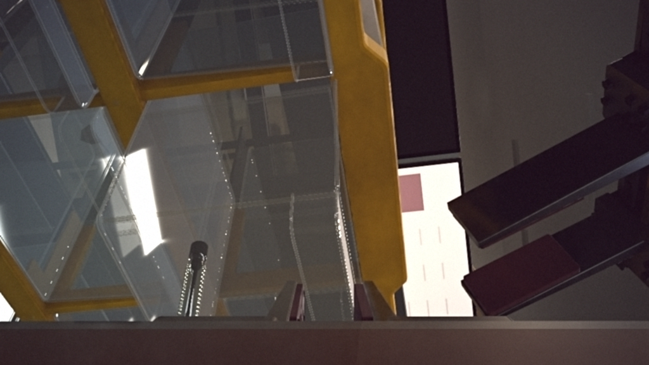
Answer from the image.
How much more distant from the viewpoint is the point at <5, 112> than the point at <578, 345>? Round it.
Approx. 15 cm.
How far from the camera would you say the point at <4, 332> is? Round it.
Approx. 10 cm.
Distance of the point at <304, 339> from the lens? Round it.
Approx. 10 cm.
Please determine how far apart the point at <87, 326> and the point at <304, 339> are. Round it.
Approx. 4 cm.
